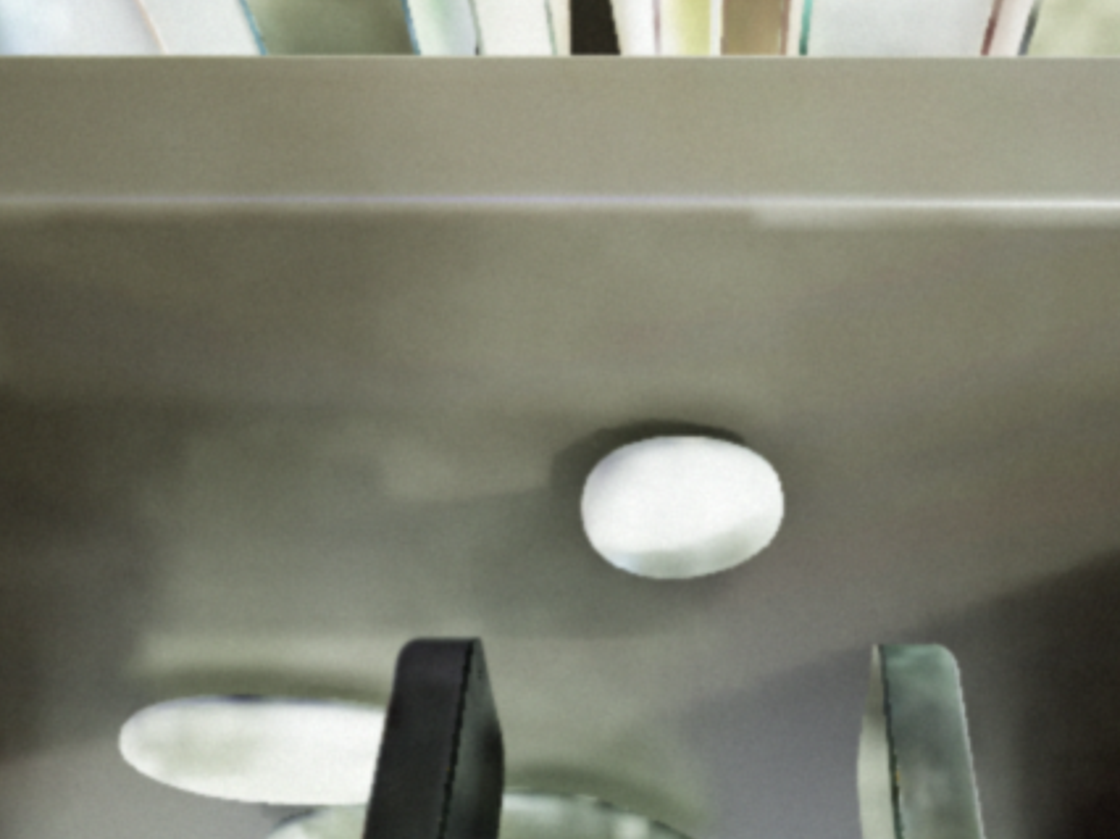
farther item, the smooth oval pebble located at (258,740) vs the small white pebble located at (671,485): The smooth oval pebble.
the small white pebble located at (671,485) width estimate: 2.1 centimetres.
